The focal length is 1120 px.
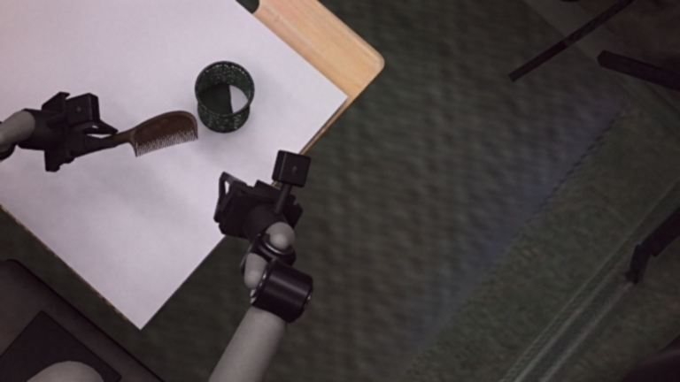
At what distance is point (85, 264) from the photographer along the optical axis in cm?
171.2

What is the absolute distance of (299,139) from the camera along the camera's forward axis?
179.4 cm

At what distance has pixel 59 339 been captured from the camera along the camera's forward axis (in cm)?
210.1

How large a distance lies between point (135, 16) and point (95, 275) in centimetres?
42.8

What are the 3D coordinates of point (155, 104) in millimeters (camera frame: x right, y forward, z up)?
(-293, 1786, 137)

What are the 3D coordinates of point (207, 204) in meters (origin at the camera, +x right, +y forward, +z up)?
(-0.207, 1.755, -0.021)

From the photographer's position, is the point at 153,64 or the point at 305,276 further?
the point at 153,64

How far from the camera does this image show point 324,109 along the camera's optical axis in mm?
1808

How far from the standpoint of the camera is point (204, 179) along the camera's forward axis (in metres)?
1.764

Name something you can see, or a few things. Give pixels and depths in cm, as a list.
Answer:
- brown comb [150, 130]: 163.8 cm
- black mesh cup [215, 102]: 179.6 cm

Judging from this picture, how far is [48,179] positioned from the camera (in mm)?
1739

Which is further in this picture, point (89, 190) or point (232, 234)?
point (89, 190)

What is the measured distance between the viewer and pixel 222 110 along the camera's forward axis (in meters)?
1.794

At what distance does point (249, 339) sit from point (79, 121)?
0.398 metres

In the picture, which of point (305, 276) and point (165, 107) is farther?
point (165, 107)

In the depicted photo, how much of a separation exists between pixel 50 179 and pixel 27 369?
0.506m

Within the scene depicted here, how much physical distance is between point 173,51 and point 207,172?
0.210m

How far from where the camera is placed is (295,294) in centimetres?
134.4
